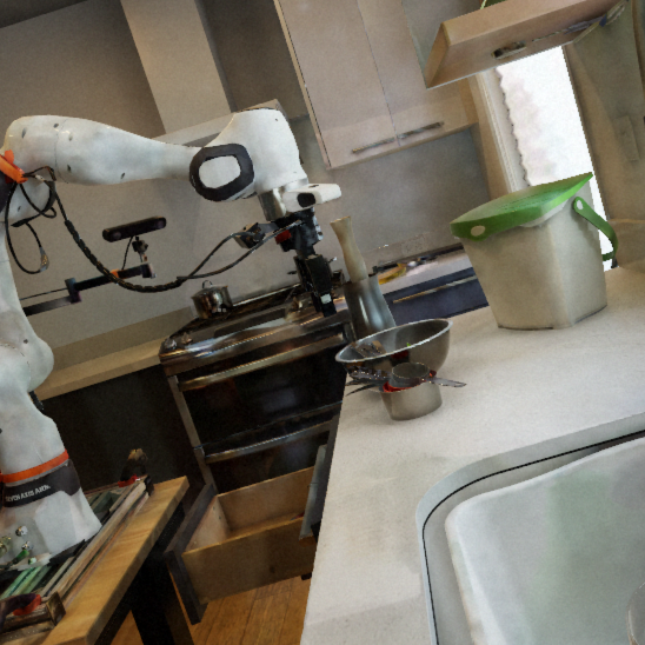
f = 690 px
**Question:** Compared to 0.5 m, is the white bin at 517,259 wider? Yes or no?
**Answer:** no

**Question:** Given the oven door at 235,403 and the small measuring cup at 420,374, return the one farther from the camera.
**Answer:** I'd go with the oven door.

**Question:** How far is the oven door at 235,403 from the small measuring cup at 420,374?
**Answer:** Roughly 1.780 m.

